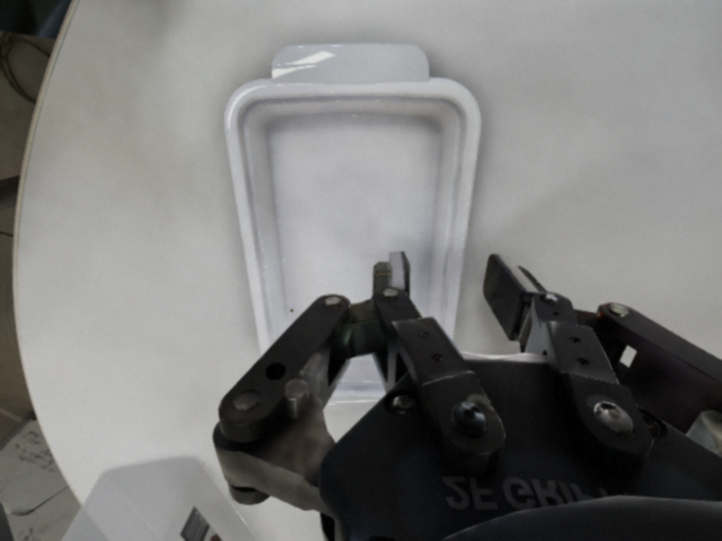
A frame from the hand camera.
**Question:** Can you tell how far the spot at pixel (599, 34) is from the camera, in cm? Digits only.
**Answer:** 14.3

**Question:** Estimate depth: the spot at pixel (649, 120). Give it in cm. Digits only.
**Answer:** 15.5

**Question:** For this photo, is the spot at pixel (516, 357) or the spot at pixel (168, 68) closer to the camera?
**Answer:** spot at pixel (516, 357)

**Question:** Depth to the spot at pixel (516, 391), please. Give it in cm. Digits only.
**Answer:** 8.7

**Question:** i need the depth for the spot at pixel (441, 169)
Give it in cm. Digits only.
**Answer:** 16.1

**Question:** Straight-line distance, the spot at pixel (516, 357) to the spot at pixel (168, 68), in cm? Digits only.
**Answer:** 17.4

